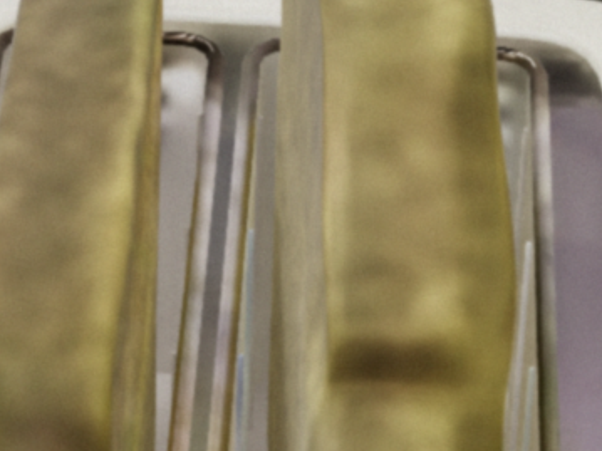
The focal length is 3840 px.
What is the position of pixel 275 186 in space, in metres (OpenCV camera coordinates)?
(-0.004, -0.005, 0.543)

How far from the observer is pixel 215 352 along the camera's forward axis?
49.0 centimetres

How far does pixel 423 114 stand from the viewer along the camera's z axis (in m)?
0.451

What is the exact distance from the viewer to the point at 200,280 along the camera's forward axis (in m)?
0.502

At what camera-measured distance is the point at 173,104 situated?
1.826 feet

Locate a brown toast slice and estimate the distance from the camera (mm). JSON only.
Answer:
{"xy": [428, 386], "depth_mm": 448}

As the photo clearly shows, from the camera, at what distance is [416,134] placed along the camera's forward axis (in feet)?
1.474

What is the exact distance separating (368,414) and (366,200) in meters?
0.026

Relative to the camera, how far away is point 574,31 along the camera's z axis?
0.553 meters

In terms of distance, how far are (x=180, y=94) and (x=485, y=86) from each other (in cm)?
10.9

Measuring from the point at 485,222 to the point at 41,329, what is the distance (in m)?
0.053

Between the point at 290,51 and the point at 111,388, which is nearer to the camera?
the point at 111,388

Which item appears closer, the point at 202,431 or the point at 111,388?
the point at 111,388

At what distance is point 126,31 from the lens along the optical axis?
19.23 inches

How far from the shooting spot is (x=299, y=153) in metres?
0.481

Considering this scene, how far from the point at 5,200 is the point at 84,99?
2.5 centimetres

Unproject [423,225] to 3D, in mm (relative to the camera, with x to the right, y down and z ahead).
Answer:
(14, 0, 442)

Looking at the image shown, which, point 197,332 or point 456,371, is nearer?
point 456,371
